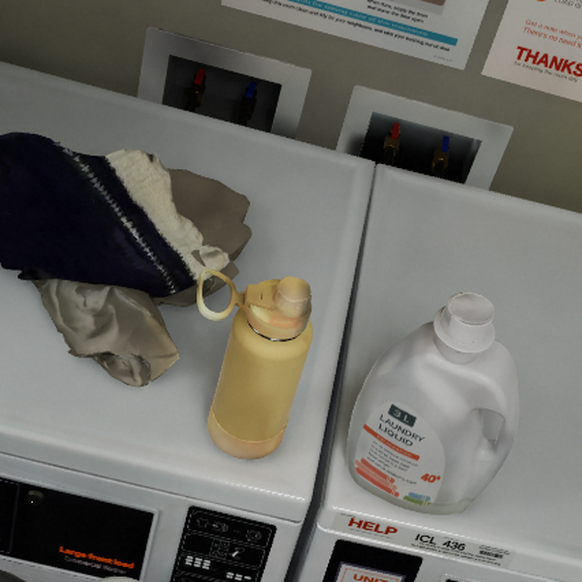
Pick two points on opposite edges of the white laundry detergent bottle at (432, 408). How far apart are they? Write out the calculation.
Physical span ≈ 18.2 cm
Edge pixels: (360, 391), (516, 429)
Span in pixels = √((516 − 360)² + (429 − 391)²) = 161 px
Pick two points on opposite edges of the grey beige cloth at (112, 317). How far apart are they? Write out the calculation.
Physical span ≈ 11.4 cm
Edge pixels: (111, 375), (114, 285)
Span in pixels = √((114 − 111)² + (375 − 285)²) = 90 px
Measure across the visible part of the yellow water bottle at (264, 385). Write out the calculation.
Physical span ≈ 8.8 cm
Edge pixels: (220, 374), (295, 394)
Span in pixels = √((295 − 220)² + (394 − 374)²) = 78 px
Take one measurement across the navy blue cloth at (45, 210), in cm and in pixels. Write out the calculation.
Physical span ≈ 17.9 cm
Edge pixels: (36, 280), (54, 142)
Span in pixels = √((54 − 36)² + (280 − 142)²) = 139 px
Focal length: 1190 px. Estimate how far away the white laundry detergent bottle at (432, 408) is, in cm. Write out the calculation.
Distance from the camera = focal length × physical span ÷ span in pixels = 1190 × 18.2 ÷ 161 = 134.5 cm
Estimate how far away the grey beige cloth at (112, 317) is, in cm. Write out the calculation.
Distance from the camera = focal length × physical span ÷ span in pixels = 1190 × 11.4 ÷ 90 = 150.7 cm
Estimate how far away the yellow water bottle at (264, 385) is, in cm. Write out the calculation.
Distance from the camera = focal length × physical span ÷ span in pixels = 1190 × 8.8 ÷ 78 = 134.3 cm
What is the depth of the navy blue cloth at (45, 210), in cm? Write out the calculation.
Distance from the camera = focal length × physical span ÷ span in pixels = 1190 × 17.9 ÷ 139 = 153.2 cm
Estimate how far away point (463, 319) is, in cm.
126.3
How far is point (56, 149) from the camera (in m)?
1.505
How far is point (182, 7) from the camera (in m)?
1.891
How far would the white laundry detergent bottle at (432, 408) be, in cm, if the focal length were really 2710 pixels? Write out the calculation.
Distance from the camera = focal length × physical span ÷ span in pixels = 2710 × 18.2 ÷ 161 = 306.3 cm
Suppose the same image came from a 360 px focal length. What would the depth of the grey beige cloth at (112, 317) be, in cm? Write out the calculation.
Distance from the camera = focal length × physical span ÷ span in pixels = 360 × 11.4 ÷ 90 = 45.6 cm
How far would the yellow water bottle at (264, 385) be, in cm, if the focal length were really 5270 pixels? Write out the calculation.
Distance from the camera = focal length × physical span ÷ span in pixels = 5270 × 8.8 ÷ 78 = 594.6 cm
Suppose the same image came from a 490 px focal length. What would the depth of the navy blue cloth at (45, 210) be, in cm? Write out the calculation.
Distance from the camera = focal length × physical span ÷ span in pixels = 490 × 17.9 ÷ 139 = 63.1 cm
